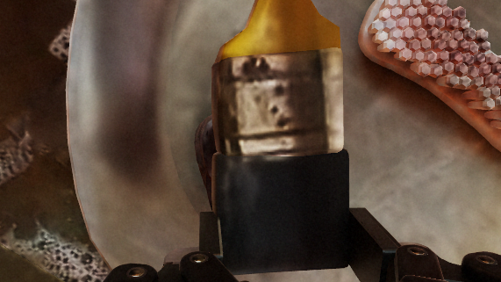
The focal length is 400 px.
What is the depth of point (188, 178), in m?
0.286
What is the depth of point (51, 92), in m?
0.290
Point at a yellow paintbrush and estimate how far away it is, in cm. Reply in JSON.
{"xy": [275, 155], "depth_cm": 15.8}
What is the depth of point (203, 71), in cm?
27.6
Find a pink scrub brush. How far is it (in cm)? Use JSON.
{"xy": [428, 50], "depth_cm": 26.4}
